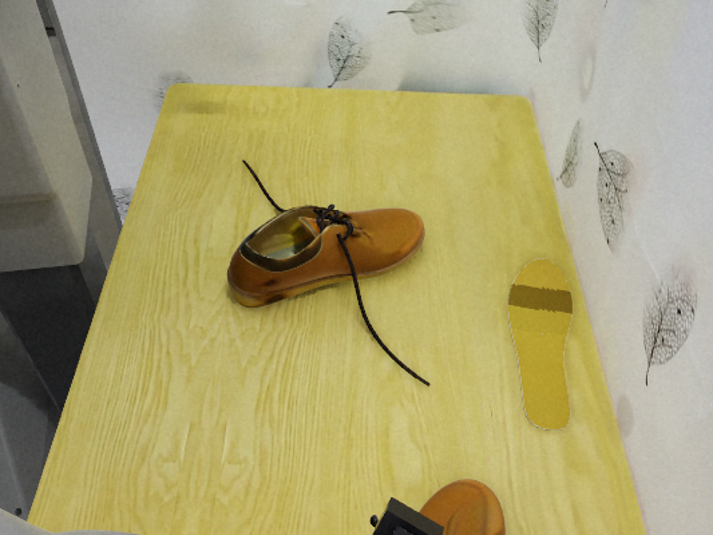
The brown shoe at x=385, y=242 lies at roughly 840 mm from the camera.
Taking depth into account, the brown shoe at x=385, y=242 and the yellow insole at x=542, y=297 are 207 mm apart.
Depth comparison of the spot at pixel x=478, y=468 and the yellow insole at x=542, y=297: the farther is the yellow insole at x=542, y=297.
